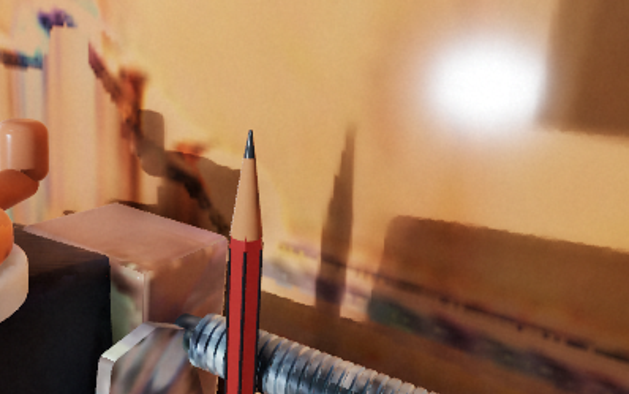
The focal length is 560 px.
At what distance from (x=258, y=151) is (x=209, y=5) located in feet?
0.123

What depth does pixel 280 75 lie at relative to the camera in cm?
13.1

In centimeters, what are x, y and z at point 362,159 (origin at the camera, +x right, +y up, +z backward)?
(1.0, 0.8, -12.6)

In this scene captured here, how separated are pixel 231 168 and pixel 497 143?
0.211ft

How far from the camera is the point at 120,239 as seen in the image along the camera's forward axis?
0.132 meters

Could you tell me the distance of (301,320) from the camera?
14.1 cm

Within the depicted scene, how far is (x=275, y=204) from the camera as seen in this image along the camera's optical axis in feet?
0.454

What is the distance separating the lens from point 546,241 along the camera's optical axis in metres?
0.112

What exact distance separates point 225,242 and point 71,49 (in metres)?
0.075

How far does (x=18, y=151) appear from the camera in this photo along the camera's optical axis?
0.118m

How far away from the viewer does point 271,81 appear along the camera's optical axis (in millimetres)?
133

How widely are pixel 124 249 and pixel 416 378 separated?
0.242 feet

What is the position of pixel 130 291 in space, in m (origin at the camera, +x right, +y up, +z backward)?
(-0.040, -0.021, -0.119)

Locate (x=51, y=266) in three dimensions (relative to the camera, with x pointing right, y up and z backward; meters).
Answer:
(-0.055, -0.014, -0.112)

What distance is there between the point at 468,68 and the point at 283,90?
4.2 cm

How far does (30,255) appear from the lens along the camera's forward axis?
117 mm

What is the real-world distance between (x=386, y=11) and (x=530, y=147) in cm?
4.0

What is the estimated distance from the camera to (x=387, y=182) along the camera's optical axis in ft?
0.408
